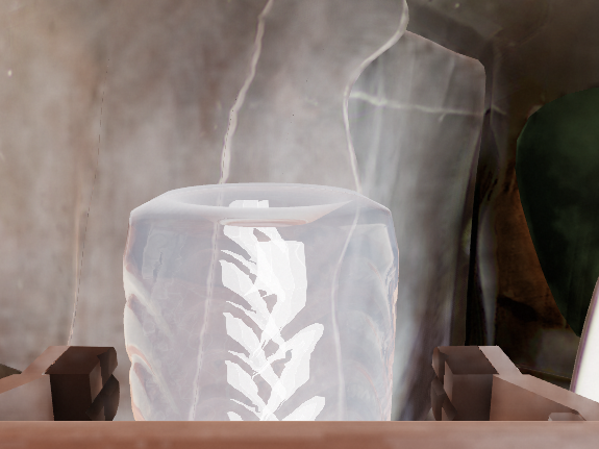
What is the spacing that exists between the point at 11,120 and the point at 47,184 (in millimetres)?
70

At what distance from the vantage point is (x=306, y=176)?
44.0cm

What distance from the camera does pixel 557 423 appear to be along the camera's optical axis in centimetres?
8.4

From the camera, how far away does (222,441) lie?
77 mm

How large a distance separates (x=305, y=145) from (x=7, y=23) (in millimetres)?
244

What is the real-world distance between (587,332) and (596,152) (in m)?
0.71

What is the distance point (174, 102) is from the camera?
13.45 inches

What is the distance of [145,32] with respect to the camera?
1.136ft

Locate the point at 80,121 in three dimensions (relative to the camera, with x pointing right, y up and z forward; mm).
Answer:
(-141, 66, 362)

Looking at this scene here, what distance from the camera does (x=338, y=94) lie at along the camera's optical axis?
46.5 centimetres

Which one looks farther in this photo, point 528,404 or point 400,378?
point 400,378

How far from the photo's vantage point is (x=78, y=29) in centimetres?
37.6

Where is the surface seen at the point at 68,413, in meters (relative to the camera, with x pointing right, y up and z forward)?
(-0.049, -0.040, 0.119)

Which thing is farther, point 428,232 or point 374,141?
point 428,232

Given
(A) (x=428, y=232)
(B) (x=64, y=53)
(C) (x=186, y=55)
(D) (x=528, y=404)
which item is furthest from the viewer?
(A) (x=428, y=232)

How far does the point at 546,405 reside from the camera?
0.347ft

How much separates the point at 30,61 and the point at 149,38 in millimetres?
121

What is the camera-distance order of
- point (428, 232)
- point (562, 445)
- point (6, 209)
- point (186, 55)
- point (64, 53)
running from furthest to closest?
1. point (428, 232)
2. point (6, 209)
3. point (64, 53)
4. point (186, 55)
5. point (562, 445)

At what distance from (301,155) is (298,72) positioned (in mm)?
65

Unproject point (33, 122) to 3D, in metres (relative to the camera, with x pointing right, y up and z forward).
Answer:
(-0.193, 0.074, 0.410)

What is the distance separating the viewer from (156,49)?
1.122 feet

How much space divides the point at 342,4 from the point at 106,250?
240 millimetres
